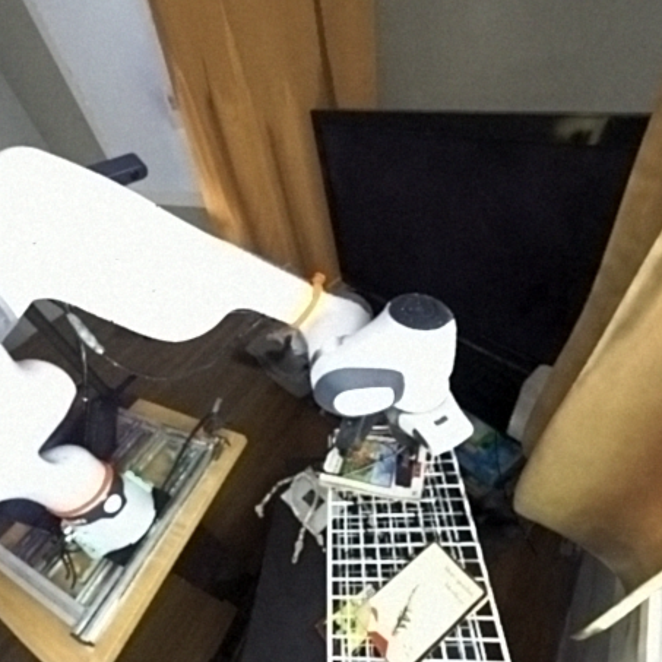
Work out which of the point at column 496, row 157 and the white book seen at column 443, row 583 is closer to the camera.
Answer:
the white book seen at column 443, row 583
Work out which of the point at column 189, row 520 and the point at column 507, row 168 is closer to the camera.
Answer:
the point at column 189, row 520
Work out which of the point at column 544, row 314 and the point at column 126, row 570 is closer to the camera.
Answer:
the point at column 126, row 570
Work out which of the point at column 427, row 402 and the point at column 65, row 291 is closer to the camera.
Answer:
the point at column 65, row 291
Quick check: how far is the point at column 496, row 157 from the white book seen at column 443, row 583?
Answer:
about 34.9 inches
